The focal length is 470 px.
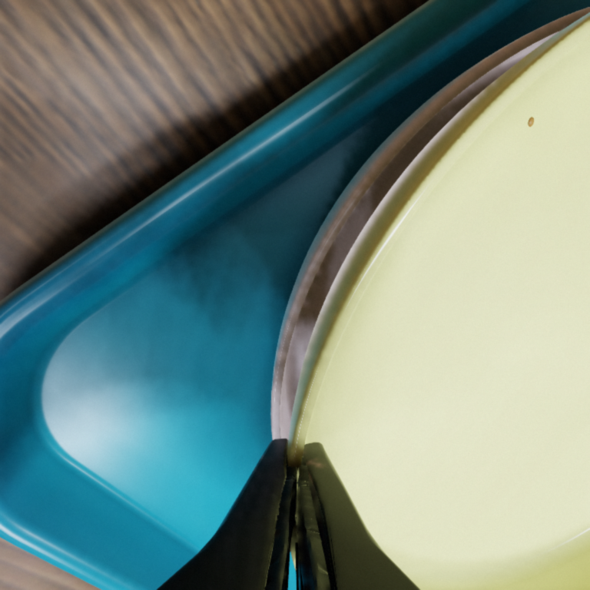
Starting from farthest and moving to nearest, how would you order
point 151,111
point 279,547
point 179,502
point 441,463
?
point 179,502 → point 441,463 → point 151,111 → point 279,547

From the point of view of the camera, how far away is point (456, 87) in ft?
0.299

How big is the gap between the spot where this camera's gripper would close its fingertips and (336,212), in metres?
0.054

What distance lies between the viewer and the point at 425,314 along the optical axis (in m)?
0.102

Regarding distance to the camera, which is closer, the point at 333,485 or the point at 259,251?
the point at 333,485

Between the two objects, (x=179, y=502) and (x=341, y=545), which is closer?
(x=341, y=545)

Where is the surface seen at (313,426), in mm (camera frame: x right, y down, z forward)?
(4, 29, 104)

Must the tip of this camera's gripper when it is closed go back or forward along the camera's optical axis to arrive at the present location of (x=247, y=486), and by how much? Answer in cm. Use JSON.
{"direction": "back", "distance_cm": 2.4}

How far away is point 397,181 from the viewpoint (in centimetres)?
8.0

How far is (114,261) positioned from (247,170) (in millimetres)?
32

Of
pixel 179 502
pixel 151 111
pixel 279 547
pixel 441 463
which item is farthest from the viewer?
pixel 179 502

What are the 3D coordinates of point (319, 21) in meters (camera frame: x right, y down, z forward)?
(0.005, -0.060, 0.103)

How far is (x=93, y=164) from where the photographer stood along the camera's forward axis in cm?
10.2

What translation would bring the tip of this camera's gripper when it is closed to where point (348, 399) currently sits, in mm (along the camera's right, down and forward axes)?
(12, -12, 10)

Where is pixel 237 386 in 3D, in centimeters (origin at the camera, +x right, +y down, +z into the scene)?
(-1.7, 2.6, 13.6)

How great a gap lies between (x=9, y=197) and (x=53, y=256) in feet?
0.050

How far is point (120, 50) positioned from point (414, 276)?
0.075 metres

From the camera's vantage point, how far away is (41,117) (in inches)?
3.74

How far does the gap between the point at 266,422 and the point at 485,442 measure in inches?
2.50

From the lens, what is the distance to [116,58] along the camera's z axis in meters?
0.094

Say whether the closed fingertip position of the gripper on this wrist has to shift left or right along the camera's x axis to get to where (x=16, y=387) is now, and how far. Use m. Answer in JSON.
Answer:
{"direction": "left", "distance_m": 0.065}

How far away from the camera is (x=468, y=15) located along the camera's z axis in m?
0.094

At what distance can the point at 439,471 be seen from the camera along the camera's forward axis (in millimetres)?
127

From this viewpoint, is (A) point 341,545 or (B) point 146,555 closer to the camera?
(A) point 341,545

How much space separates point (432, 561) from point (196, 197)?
0.424 ft

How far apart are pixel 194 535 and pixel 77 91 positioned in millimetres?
138

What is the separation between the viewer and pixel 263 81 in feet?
0.345
